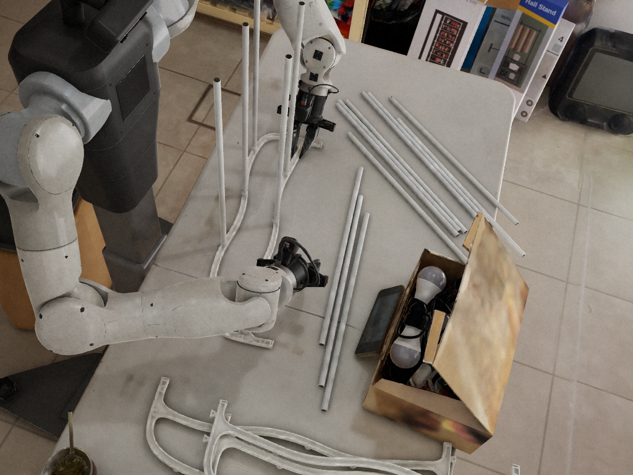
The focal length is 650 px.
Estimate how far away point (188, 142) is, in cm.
254.8
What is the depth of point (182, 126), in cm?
259.0
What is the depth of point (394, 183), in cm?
161.2
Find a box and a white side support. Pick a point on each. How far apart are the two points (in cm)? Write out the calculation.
Box: at (466, 365), depth ≈ 112.0 cm
White side support: at (221, 424), depth ≈ 121.4 cm
Difference in the image plane ≈ 45.3 cm
Depth difference = 121.4 - 112.0 = 9.4 cm
Total distance = √(difference in the image plane² + depth difference²) = √(45.3² + 9.4²) = 46.3 cm
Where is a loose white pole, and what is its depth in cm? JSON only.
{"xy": [371, 135], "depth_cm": 169.1}
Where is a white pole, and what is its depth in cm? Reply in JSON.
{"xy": [219, 125], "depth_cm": 114.0}
